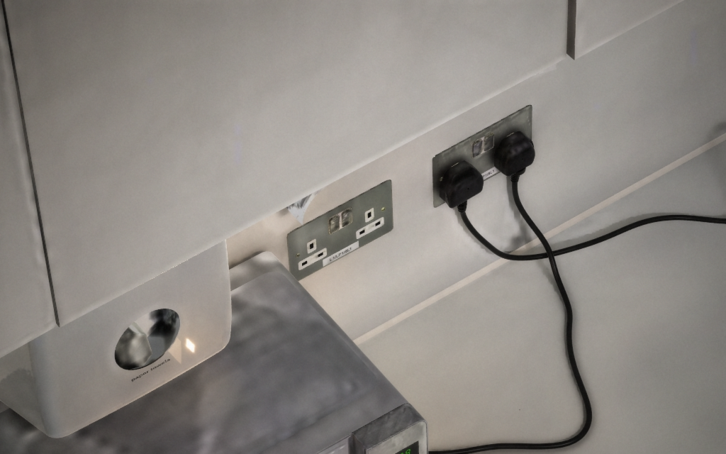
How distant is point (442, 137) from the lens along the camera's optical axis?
3.25m

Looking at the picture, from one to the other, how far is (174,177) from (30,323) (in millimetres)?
187

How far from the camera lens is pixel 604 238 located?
347.8 centimetres

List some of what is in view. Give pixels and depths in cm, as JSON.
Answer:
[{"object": "black plug", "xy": [520, 157], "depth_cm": 332.8}, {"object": "wall socket", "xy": [371, 205], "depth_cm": 324.6}, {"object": "black power cord", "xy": [670, 216], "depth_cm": 350.6}]

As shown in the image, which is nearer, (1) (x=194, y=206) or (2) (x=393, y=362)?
(1) (x=194, y=206)

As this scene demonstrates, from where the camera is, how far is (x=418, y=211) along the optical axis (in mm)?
3313

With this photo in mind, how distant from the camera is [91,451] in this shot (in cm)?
297.5

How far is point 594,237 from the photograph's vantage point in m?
3.50

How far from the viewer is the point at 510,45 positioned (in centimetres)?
273.6

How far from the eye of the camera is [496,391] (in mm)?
3341

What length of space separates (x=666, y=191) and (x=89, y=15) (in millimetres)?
1349

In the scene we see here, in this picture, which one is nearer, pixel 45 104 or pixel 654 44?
pixel 45 104

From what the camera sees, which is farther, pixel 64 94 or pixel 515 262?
pixel 515 262

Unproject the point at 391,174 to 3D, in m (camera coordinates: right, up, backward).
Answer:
(0.033, 0.060, -3.237)

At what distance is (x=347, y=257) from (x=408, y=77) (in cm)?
64.2

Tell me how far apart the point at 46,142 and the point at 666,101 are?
1.25 m

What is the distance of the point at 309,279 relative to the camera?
10.712 ft

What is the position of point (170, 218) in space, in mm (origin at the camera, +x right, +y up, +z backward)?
(-177, 8, -2587)
